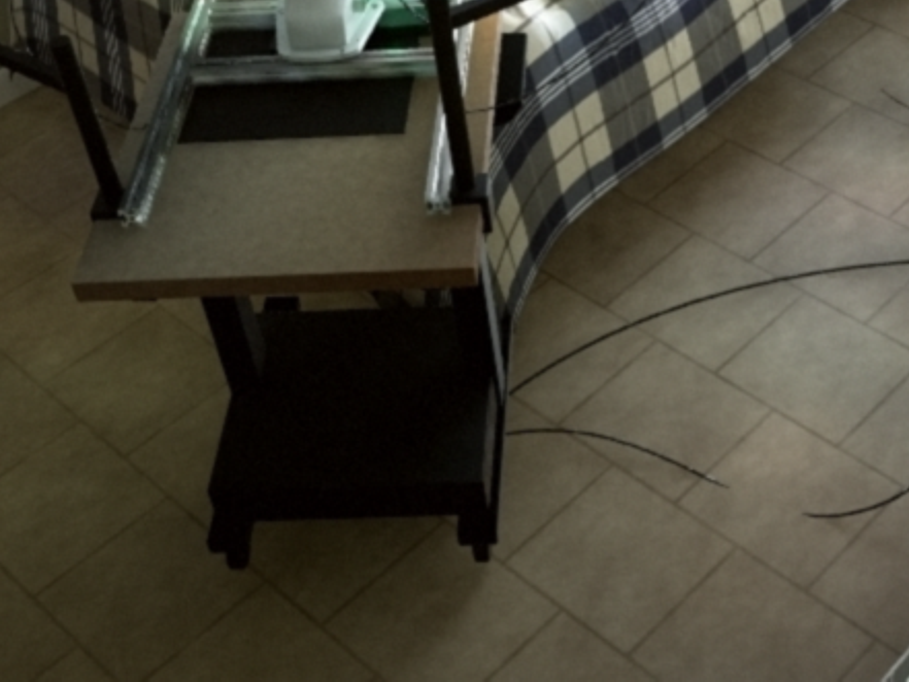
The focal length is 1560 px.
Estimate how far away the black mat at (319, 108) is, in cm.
258.4
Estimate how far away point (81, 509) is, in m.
2.927
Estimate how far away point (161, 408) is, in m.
3.107
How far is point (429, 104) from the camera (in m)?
2.542
